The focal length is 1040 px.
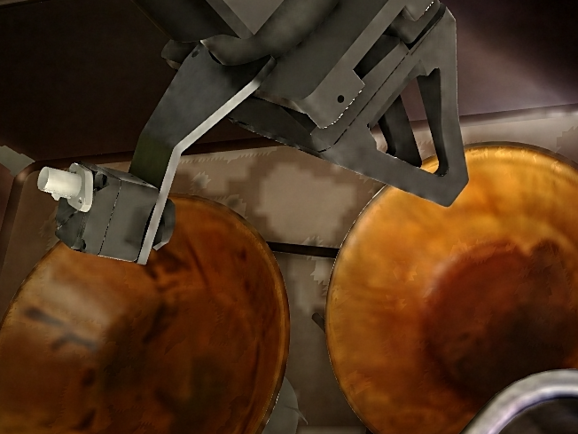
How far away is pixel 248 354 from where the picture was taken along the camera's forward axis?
625 millimetres

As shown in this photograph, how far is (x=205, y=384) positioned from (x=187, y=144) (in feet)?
1.045

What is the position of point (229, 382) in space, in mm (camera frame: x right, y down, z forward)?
(-35, 98, 624)

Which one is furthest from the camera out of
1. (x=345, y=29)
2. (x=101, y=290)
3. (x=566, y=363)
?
(x=101, y=290)

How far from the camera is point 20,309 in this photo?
2.182 ft

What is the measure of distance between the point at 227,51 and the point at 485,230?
0.280 m

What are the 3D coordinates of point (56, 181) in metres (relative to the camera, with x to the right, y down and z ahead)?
(-0.070, -0.011, 0.326)

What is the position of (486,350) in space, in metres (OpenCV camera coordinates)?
(0.108, 0.073, 0.566)

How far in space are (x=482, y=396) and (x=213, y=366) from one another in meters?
0.168

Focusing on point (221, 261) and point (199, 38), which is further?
point (221, 261)

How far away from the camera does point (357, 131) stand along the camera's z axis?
0.342m

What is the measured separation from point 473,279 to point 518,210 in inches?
1.83

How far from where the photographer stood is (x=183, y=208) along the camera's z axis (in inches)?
25.24

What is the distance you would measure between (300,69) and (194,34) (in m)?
0.034

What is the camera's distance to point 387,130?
1.361ft

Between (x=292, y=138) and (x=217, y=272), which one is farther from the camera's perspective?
(x=217, y=272)

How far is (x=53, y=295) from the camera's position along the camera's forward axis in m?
0.672

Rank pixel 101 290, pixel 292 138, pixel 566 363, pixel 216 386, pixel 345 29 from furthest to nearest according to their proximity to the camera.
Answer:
pixel 101 290 > pixel 216 386 > pixel 566 363 > pixel 292 138 > pixel 345 29

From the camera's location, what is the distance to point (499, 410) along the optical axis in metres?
0.377

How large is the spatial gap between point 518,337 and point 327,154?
0.259 meters

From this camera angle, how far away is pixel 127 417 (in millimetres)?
647

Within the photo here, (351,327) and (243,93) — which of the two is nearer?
(243,93)

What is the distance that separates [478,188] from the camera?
1.879 feet
